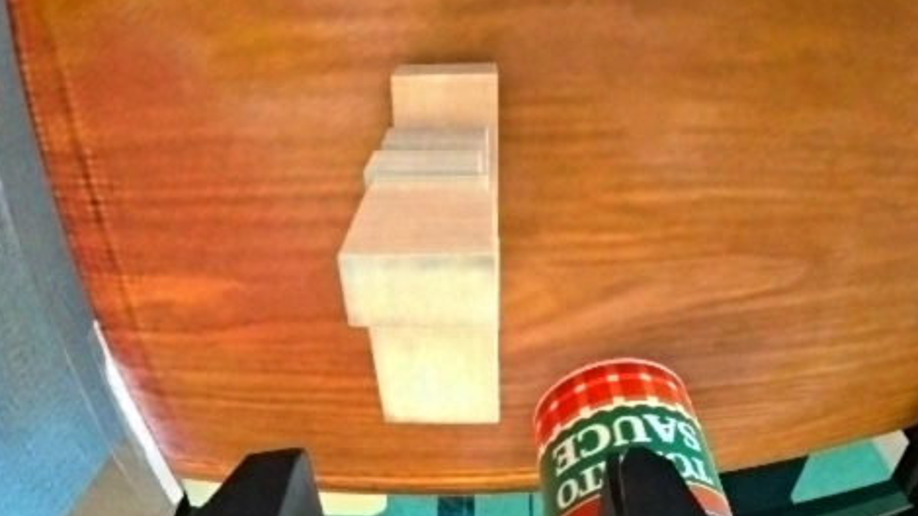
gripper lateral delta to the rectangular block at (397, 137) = Left by 2 cm
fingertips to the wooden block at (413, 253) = 4 cm
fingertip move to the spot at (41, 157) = Left by 17 cm, up by 3 cm, forward by 11 cm
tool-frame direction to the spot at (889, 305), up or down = Down
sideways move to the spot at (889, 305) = Right by 19 cm
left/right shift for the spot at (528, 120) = Right by 2 cm
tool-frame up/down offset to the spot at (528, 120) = Up by 4 cm
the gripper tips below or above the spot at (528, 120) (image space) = Below
